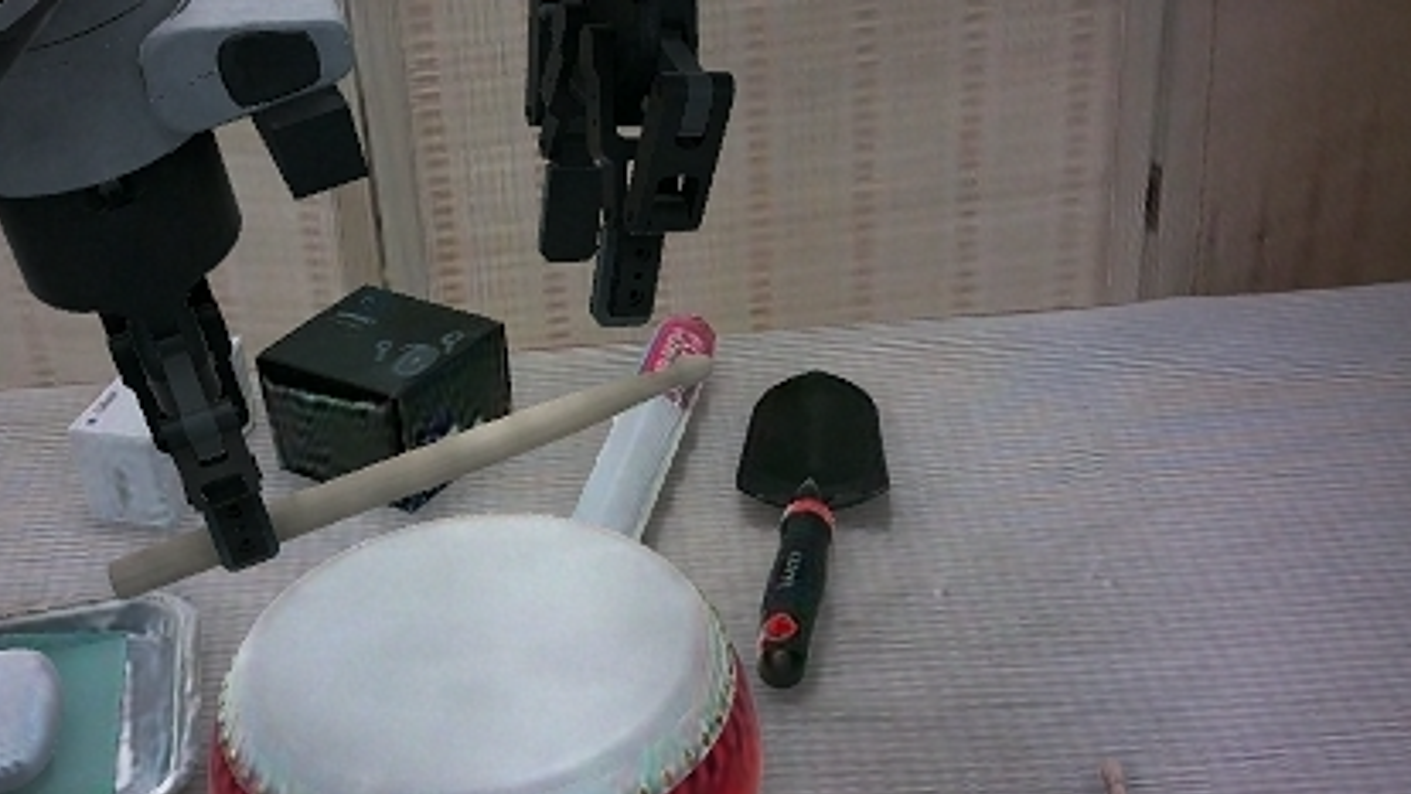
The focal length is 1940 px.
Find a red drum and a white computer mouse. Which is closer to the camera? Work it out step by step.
Red drum: at (529, 788), depth ≈ 73.9 cm
White computer mouse: at (8, 724), depth ≈ 95.2 cm
Depths: 73.9 < 95.2
Answer: red drum
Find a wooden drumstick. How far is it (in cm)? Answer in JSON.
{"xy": [284, 516], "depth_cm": 72.3}
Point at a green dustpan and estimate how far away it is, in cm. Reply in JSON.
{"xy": [90, 734], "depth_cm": 98.8}
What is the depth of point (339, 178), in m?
0.62
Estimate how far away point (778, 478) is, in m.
1.13
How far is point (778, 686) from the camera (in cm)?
97.1
